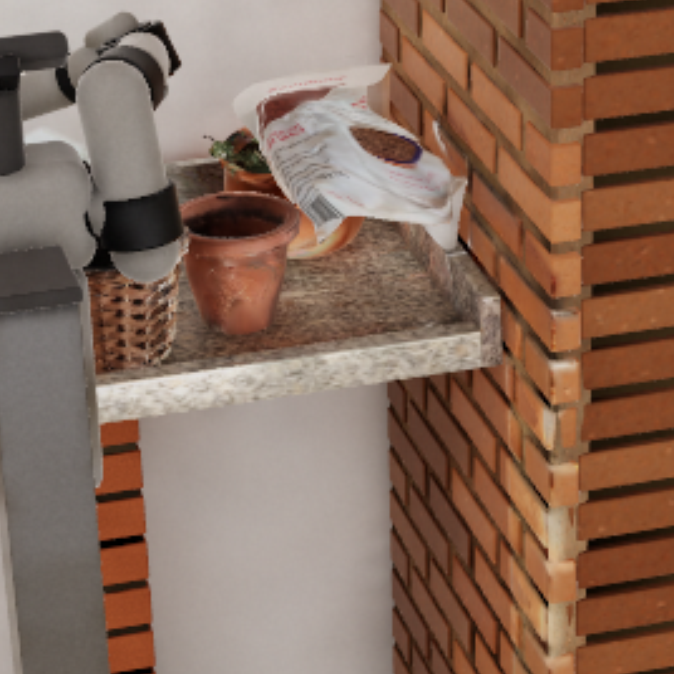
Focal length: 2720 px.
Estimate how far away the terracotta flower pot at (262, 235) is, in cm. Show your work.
True size ≈ 19.7 cm
Edges: (240, 191), (240, 333)
Size in the image = 333 - 191 = 142 px
Depth = focal length × true size / size in the image = 2720 × 19.7 / 142 = 377.4 cm
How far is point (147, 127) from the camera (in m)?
3.038
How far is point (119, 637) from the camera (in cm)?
380.8
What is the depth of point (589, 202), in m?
3.296
